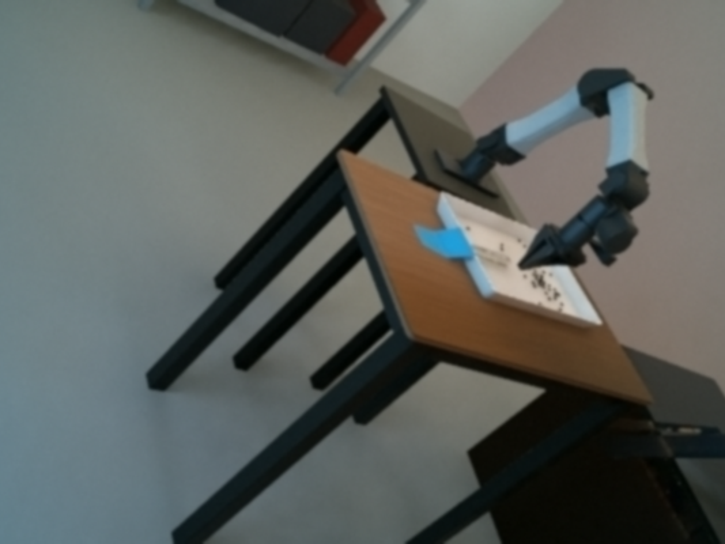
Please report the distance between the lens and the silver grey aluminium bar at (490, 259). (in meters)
1.9 m
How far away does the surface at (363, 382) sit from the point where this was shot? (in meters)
1.6 m
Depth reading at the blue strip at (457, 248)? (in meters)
1.8 m
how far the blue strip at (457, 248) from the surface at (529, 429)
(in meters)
1.1 m
